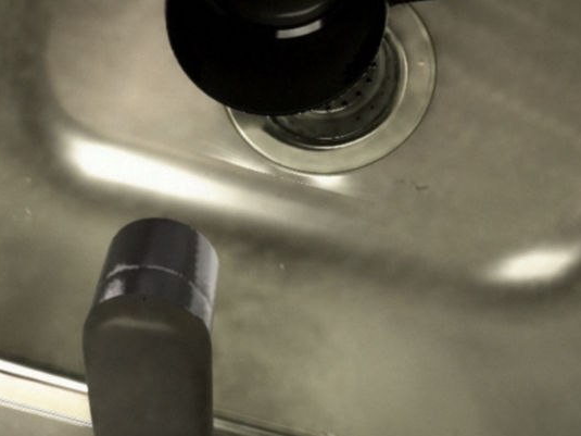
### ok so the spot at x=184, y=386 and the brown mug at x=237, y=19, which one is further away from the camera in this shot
the brown mug at x=237, y=19

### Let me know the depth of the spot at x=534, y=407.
around 16.6 in

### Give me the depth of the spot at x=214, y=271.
around 6.2 in

